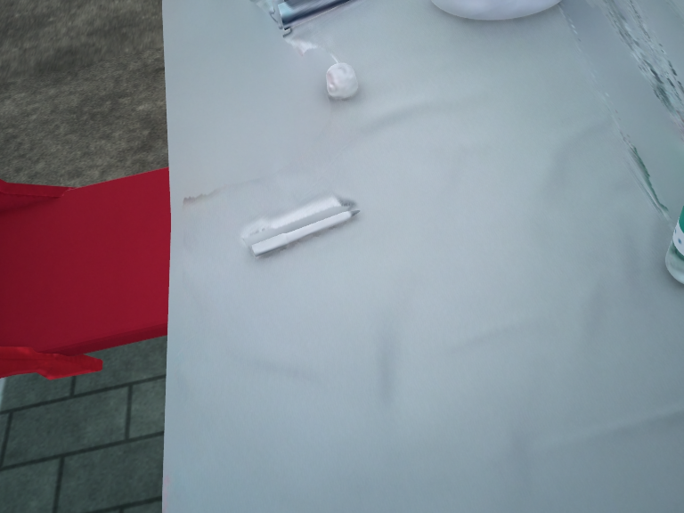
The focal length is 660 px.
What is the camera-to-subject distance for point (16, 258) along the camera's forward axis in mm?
1186

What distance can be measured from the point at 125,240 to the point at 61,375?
254 millimetres

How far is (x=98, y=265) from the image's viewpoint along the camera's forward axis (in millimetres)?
1140

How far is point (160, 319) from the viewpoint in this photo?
40.81 inches

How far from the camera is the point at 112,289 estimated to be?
1.097 metres

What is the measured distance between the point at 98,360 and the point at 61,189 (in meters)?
0.398

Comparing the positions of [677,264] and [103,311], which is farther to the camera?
[103,311]

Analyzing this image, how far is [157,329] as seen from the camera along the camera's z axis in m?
1.038

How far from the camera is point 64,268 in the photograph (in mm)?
1149

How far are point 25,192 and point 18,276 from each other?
0.199 meters

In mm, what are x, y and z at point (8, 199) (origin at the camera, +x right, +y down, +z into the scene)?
(-640, -110, 1266)

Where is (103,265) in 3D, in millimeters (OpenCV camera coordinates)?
(-411, 16, 1137)

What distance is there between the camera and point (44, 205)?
4.184 feet

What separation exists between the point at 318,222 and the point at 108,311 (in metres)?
0.458

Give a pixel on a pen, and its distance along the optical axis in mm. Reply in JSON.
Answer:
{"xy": [316, 228], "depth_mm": 796}

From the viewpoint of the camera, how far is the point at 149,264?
3.682ft

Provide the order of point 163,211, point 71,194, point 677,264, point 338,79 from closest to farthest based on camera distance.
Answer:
point 677,264 → point 338,79 → point 163,211 → point 71,194

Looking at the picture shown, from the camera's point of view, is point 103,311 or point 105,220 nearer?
point 103,311
